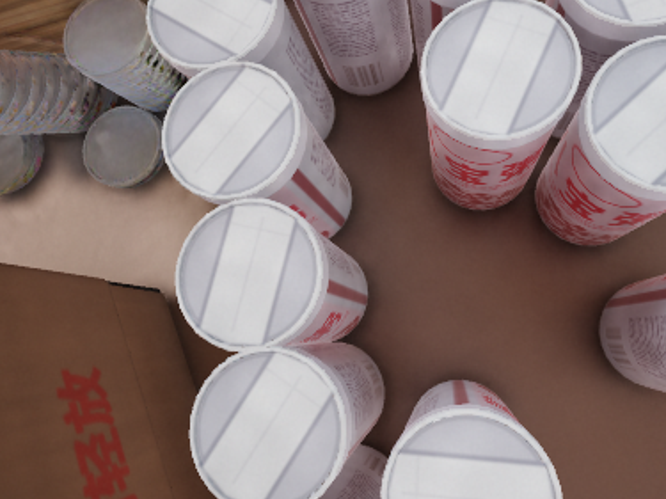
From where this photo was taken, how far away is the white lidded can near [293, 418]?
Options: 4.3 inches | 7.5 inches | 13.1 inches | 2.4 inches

7.5 inches

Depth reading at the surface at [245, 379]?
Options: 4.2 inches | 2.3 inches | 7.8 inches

7.8 inches

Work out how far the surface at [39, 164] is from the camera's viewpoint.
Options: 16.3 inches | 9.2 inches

16.3 inches

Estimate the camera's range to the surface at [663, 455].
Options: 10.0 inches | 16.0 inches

10.0 inches

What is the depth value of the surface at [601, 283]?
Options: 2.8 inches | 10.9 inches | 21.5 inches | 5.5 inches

10.9 inches

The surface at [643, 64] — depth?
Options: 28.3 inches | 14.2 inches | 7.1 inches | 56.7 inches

7.1 inches

